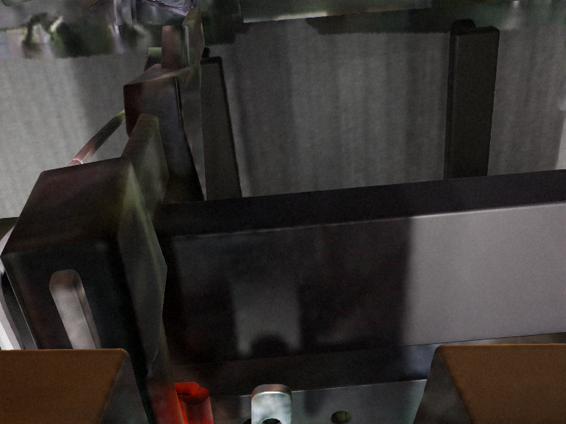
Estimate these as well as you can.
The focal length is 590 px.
> How far is point (262, 416) from me, looking through this camera? Measure in cm. No need to be exact. Say it as you would aloud.
Sixteen centimetres
> Between point (186, 238) and point (314, 69), which is further from where the shot was taken?
Point (314, 69)
> Which is farther from the spot the photo was taken from, point (506, 109) or point (429, 242)?
Point (506, 109)
